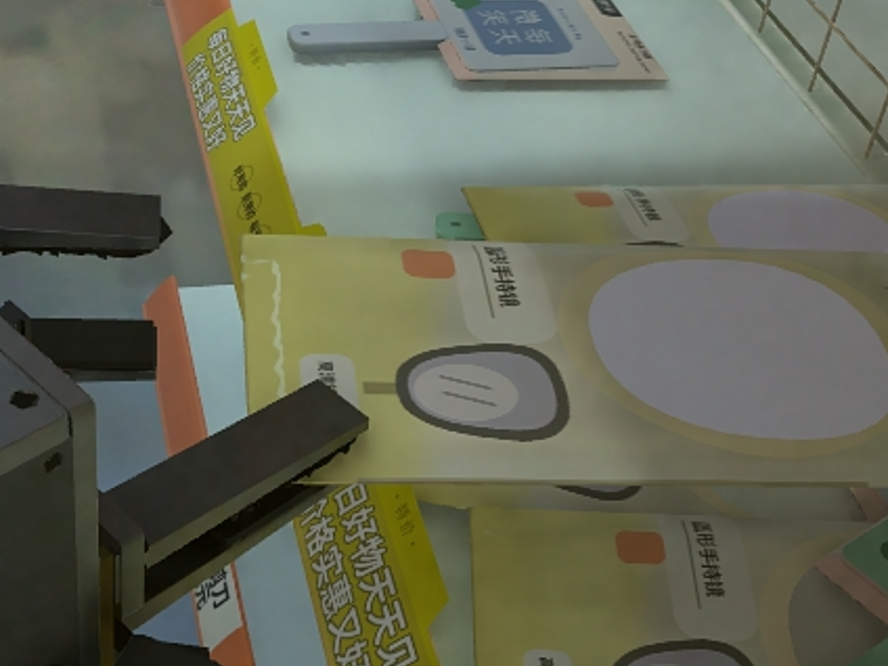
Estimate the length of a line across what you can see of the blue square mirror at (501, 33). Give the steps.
Actual size: about 19.5 cm
Edges: (287, 37), (636, 32)
Size in the image = sqrt((636 - 287)^2 + (37 - 32)^2) = 349 px
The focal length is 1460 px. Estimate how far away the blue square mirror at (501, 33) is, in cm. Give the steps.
Distance from the camera = focal length * actual size / size in the image = 1460 * 19.5 / 349 = 81.6 cm
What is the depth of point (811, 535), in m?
0.500
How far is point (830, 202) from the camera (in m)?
0.673
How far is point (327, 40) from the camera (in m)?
0.761
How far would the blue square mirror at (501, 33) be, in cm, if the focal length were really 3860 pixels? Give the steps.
Distance from the camera = focal length * actual size / size in the image = 3860 * 19.5 / 349 = 215.7 cm
